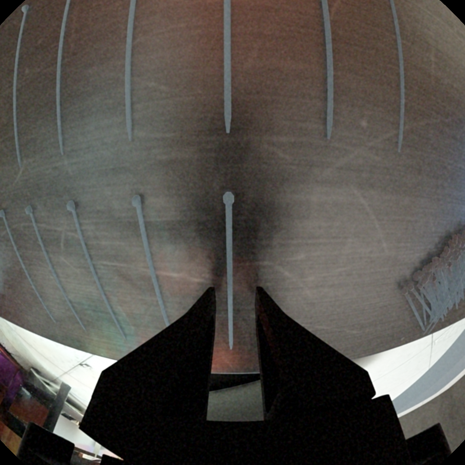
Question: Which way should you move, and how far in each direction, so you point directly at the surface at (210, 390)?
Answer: 3.4 cm left and 24.1 cm down

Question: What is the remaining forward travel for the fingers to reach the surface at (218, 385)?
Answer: approx. 4.3 cm

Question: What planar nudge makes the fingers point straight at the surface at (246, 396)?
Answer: 1.5 cm right and 18.9 cm down

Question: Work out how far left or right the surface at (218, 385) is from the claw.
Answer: 2.1 cm left

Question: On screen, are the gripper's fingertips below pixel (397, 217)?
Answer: yes

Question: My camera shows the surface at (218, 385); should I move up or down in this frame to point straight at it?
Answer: down

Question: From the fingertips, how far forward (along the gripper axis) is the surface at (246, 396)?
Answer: approx. 1.3 cm

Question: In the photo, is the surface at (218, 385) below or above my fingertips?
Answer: below

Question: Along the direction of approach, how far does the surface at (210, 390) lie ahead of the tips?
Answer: approx. 4.1 cm

